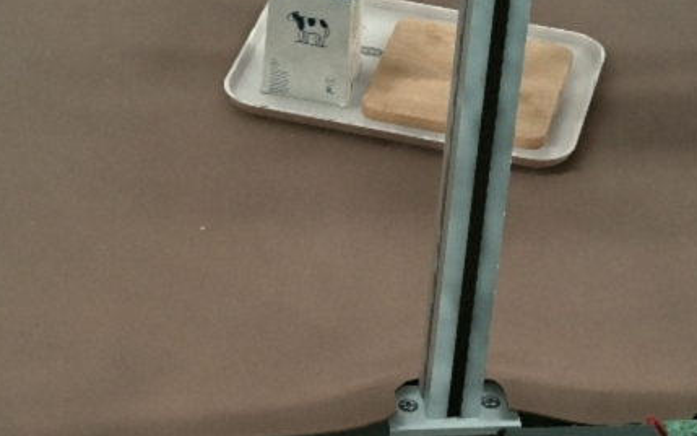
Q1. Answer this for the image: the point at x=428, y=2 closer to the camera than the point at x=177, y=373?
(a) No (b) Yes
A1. a

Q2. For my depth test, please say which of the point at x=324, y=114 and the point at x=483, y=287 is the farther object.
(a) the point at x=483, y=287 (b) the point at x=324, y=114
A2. b

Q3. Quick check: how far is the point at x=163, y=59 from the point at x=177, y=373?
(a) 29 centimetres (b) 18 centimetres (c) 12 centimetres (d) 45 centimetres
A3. d

